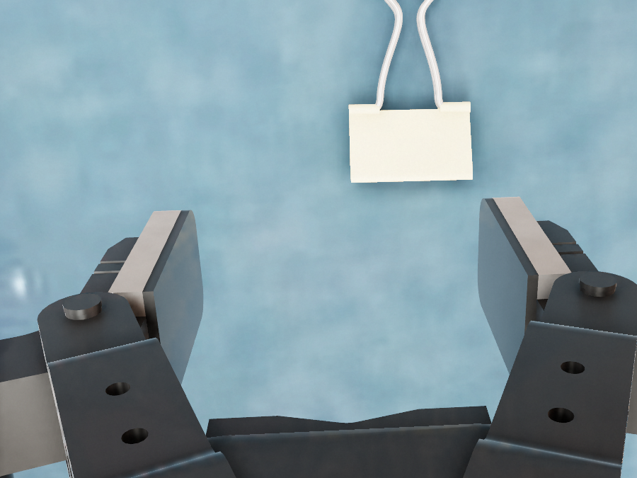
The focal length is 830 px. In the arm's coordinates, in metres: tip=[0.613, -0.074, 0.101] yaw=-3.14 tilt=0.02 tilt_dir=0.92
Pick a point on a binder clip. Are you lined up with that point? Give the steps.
Binder clip: pixel (407, 152)
Spot straight below the gripper: (338, 139)
Offset right in the picture ≈ 0.018 m
Offset up in the picture ≈ -0.001 m
Picture right, in the arm's axes = (cos(yaw), sin(yaw)) = (cos(-3.14), sin(-3.14)) = (-1.000, -0.002)
Picture up, in the arm's axes = (-sin(yaw), cos(yaw)) = (0.002, -1.000)
Move = offset right * picture right + offset up * picture up = 0.018 * (-1.000, -0.002) + (-0.001) * (0.002, -1.000) = (-0.018, 0.001) m
Target = tip + move = (0.613, -0.074) + (-0.018, 0.001) = (0.595, -0.073) m
Distance to move = sqrt((-0.018)^2 + 0.001^2) = 0.018 m
Lined up (within 0.02 m)? 0.018 < 0.02, so yes
